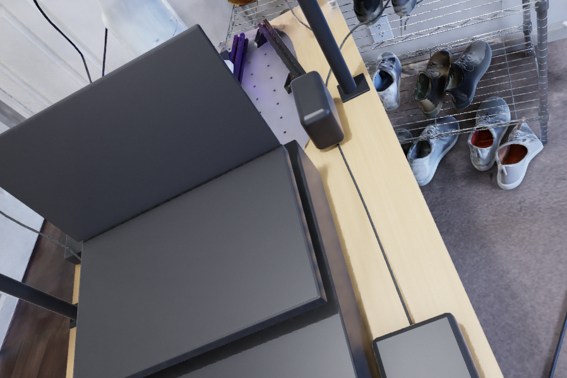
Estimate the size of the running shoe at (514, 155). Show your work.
Actual size ≈ 20.5 cm
Endpoints: (497, 182), (531, 130)
Apparent size = sqrt((531 - 497)^2 + (182 - 130)^2) = 62 px
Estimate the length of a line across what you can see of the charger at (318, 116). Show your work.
Actual size ≈ 13.1 cm
Endpoints: (304, 74), (328, 147)
Apparent size = sqrt((328 - 304)^2 + (147 - 74)^2) = 77 px
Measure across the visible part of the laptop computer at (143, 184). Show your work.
Actual size ≈ 35.9 cm
Endpoints: (100, 77), (210, 350)
Apparent size = sqrt((210 - 100)^2 + (350 - 77)^2) = 294 px
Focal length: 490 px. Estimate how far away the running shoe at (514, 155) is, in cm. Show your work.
Distance = focal length * actual size / apparent size = 490 * 20.5 / 62 = 162.0 cm
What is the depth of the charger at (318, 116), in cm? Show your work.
Distance = focal length * actual size / apparent size = 490 * 13.1 / 77 = 83.4 cm
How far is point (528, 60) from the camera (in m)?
1.755
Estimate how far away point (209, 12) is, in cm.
174.0
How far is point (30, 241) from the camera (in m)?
2.357
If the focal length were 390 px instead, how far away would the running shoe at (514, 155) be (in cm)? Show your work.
Distance = focal length * actual size / apparent size = 390 * 20.5 / 62 = 129.0 cm
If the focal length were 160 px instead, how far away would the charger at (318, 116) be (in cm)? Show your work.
Distance = focal length * actual size / apparent size = 160 * 13.1 / 77 = 27.2 cm
